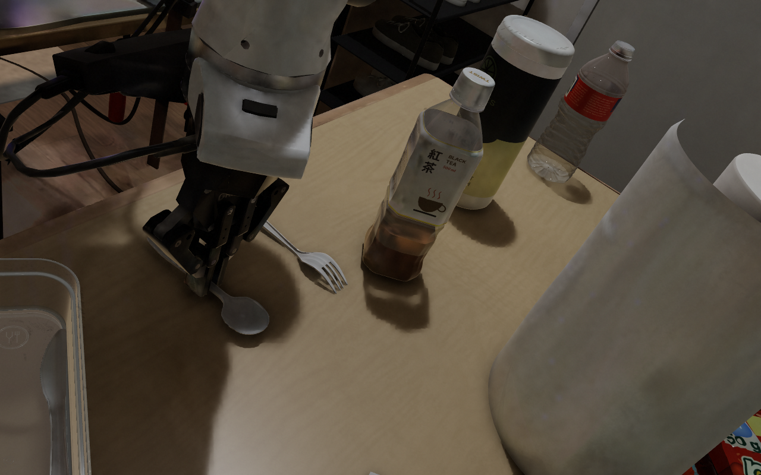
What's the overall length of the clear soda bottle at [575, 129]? roughly 18.4 centimetres
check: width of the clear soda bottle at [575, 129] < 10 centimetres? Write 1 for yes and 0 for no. 1
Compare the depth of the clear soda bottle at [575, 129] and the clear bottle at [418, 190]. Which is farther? the clear soda bottle
